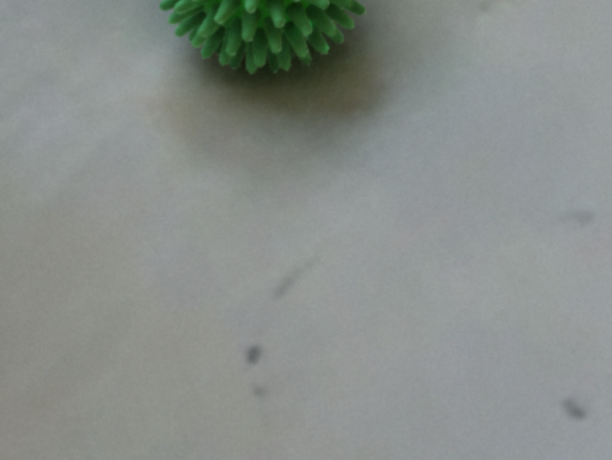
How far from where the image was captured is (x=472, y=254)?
623 millimetres

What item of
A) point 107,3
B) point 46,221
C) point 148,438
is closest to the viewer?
point 148,438

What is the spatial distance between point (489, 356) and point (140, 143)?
8.2cm

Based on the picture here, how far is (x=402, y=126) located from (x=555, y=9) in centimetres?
4.2

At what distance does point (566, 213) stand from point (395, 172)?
0.104ft

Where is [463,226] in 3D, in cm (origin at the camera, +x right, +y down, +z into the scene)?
(2.7, -0.1, 62.8)

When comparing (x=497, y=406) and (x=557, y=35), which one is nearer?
(x=497, y=406)

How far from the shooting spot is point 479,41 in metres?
0.663

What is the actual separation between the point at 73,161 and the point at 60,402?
0.059 m

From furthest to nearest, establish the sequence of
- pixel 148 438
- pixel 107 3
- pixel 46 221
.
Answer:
pixel 107 3
pixel 46 221
pixel 148 438

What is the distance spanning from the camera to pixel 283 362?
0.607 metres

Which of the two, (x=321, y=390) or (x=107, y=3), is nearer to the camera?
(x=321, y=390)

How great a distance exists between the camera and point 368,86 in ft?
2.151

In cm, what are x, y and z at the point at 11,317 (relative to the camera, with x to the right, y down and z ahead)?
(-5.0, 1.5, 61.8)

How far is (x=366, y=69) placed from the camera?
65.9 cm

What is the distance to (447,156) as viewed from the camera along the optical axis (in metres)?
0.641

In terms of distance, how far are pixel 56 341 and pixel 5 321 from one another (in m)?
0.010

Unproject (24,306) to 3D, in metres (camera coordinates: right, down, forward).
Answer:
(-0.048, 0.013, 0.619)

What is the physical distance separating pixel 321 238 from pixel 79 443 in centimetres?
6.1

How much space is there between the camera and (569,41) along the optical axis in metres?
0.662

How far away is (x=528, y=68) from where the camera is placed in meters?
0.657

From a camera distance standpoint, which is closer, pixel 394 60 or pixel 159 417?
pixel 159 417

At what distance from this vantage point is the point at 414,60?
0.660 metres
